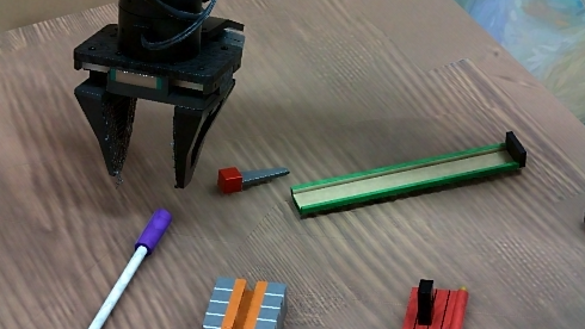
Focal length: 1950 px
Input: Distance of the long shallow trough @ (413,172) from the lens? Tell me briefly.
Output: Close to 1.45 m.
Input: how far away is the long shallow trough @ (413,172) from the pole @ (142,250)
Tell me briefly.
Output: That's roughly 0.22 m.
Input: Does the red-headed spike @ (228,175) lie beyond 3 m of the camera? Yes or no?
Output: no
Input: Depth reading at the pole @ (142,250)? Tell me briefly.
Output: Estimated at 1.38 m.
